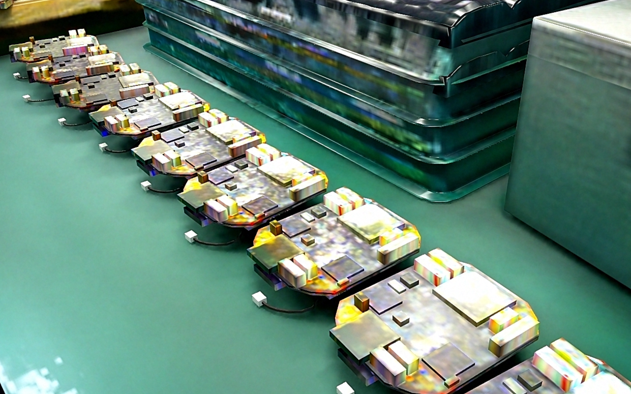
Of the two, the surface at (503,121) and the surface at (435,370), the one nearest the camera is the surface at (435,370).
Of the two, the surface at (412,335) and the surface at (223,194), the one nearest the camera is the surface at (412,335).
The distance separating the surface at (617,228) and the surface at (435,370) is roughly 92 millimeters.
